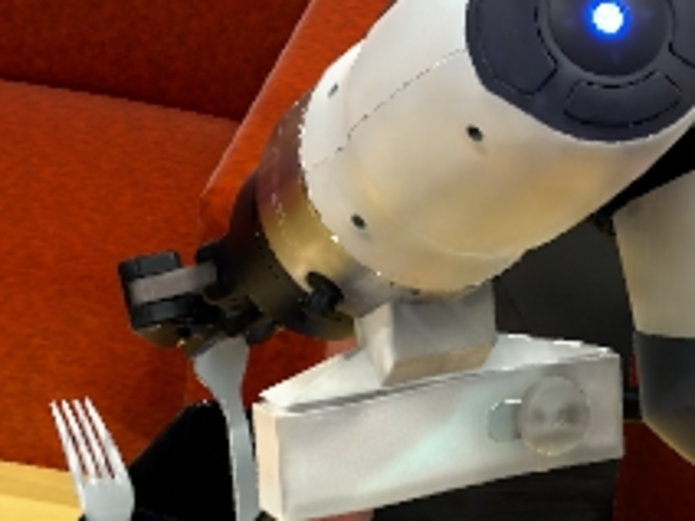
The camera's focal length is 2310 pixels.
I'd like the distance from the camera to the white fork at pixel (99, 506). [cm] about 88.0 centimetres
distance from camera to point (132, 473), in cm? about 91.4 centimetres
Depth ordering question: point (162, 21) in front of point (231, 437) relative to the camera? no
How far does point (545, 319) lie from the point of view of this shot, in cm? about 258.6 centimetres
